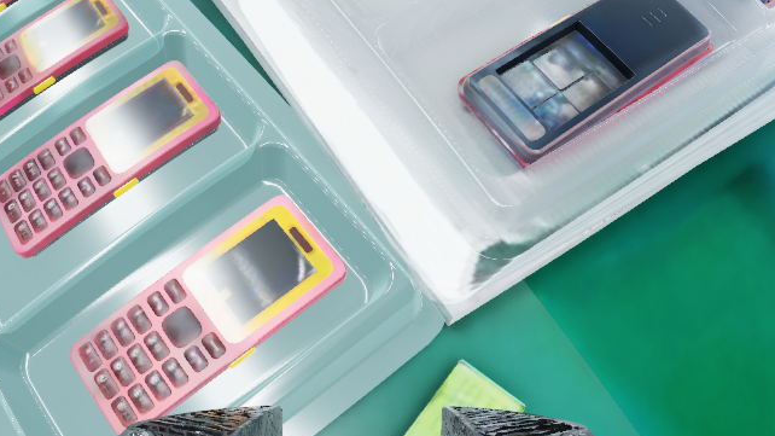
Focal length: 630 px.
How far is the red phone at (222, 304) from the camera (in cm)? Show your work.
Actual span ≈ 11.9 cm
Edge pixels: (94, 398), (319, 233)
Apparent span = √((319 - 94)² + (398 - 233)²) = 279 px
Depth = focal length · actual span / apparent span = 630 · 11.9 / 279 = 26.9 cm
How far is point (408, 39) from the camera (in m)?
0.26
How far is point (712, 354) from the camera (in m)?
0.27
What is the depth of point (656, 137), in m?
0.24
